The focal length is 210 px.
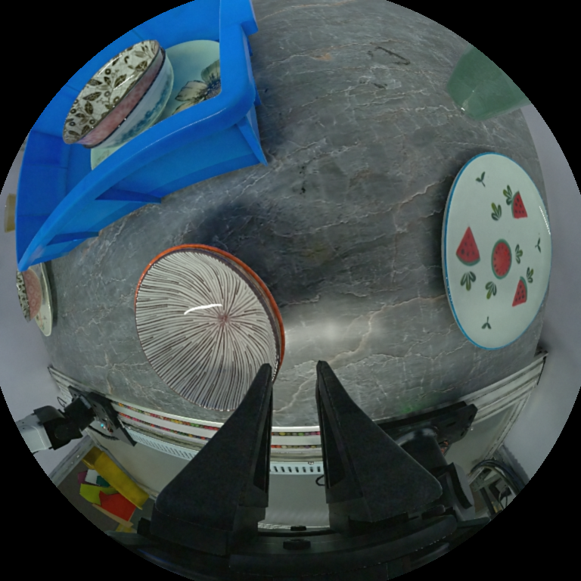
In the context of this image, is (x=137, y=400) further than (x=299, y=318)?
Yes

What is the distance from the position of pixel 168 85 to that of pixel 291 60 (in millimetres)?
124

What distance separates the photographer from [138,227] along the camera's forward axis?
17.7 centimetres

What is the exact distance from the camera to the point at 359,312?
0.568 ft

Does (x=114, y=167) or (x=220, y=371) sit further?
(x=220, y=371)

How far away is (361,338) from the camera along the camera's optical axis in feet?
0.584

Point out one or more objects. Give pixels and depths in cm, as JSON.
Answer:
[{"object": "striped bowl", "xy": [212, 358], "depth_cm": 16.3}, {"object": "white plate", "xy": [513, 271], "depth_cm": 13.7}]

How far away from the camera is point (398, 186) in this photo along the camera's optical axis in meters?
0.145

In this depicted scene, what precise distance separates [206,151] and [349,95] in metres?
0.140

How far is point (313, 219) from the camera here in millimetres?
160

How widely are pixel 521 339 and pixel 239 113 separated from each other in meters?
0.378

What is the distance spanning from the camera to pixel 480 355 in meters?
0.168

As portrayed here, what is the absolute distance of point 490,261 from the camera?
5.54 inches

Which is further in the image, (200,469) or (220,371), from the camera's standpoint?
(220,371)

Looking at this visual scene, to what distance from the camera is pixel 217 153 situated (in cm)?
11.5

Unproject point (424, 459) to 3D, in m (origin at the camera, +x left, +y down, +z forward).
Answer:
(-0.139, 0.175, 0.136)

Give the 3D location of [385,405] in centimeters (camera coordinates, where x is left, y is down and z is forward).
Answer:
(-10.5, 12.7, 19.2)

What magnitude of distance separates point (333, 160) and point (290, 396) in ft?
0.737
